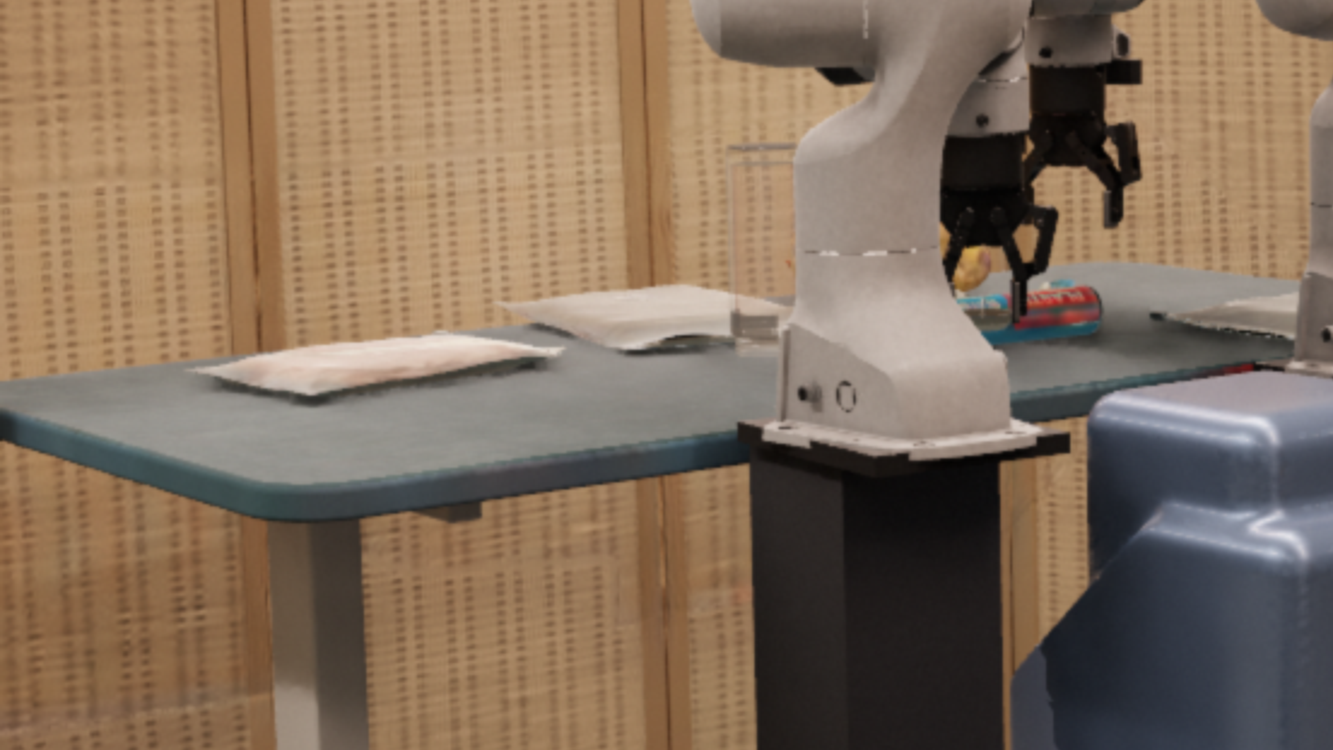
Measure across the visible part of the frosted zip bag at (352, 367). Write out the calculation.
Real size: about 28.3 cm
Edge pixels: (229, 383), (532, 345)
Apparent size = sqrt((532 - 229)^2 + (383 - 345)^2) = 305 px
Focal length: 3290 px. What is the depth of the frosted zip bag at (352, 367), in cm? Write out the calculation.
Depth = focal length * real size / apparent size = 3290 * 28.3 / 305 = 305.3 cm
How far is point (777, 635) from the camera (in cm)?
254.3
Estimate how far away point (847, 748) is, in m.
2.46
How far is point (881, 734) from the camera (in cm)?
247.6
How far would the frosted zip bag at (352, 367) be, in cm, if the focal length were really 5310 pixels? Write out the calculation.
Depth = focal length * real size / apparent size = 5310 * 28.3 / 305 = 492.7 cm
